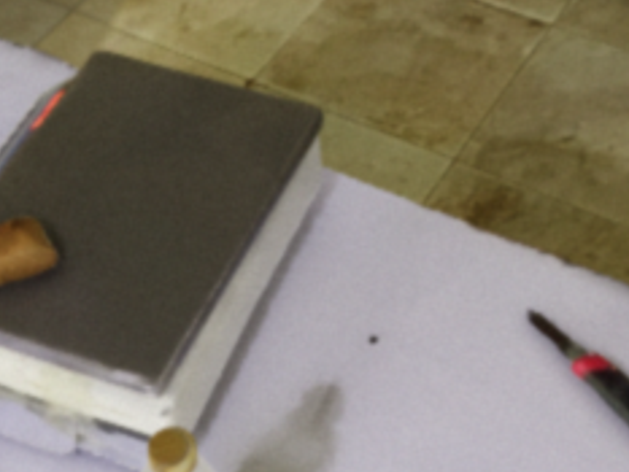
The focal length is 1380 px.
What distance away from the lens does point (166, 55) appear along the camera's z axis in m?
2.898

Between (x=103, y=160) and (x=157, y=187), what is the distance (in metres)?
0.060

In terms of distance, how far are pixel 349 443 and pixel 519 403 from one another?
0.151 m

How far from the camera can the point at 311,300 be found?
1250 mm

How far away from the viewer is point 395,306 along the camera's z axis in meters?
1.247

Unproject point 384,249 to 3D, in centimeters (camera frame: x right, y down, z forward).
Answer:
(6.5, 1.3, 129.3)

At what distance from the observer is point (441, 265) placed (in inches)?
50.40

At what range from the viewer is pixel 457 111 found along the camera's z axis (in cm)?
278.8

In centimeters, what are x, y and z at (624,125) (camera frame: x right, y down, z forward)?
(60.3, -21.4, 276.5)

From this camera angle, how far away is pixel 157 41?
9.601 feet

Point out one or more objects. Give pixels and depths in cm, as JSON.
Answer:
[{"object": "white digital scale", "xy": [203, 225], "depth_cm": 115.2}]

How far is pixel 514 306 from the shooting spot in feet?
4.097

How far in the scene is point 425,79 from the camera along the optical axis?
2852mm

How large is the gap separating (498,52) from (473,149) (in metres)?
0.293

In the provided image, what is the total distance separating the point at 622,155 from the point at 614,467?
1648mm
